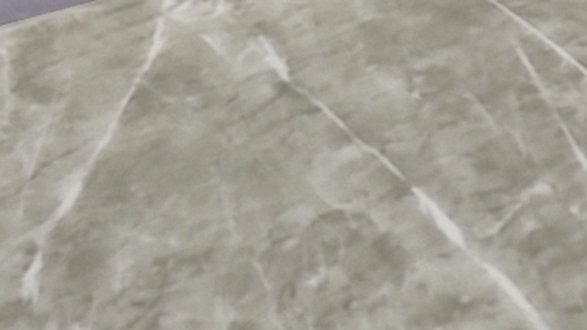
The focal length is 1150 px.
Question: Tell me how far into the scene the spot at pixel column 59, row 214 sits, measured from the camera.
Answer: I'd estimate 416 mm.

Question: Of the spot at pixel column 156, row 321 and the spot at pixel column 319, row 100, which lies nearer to the camera?
Answer: That's the spot at pixel column 156, row 321.

Question: Compute the depth of the spot at pixel column 343, row 87 in camera coordinates.
Answer: 464 mm, roughly.

Question: what depth is the spot at pixel column 559, row 273 at
Answer: The camera is 389 mm from the spot at pixel column 559, row 273.

Question: Distance of the spot at pixel column 542, row 157 from the lens?
Answer: 431 mm.

Question: Guess how far the spot at pixel column 270, row 252 is from the lens.
Answer: About 399 mm from the camera.

Question: Determine the distance from the spot at pixel column 559, row 273 to the spot at pixel column 542, row 157.
Answer: Somewhere around 57 mm.

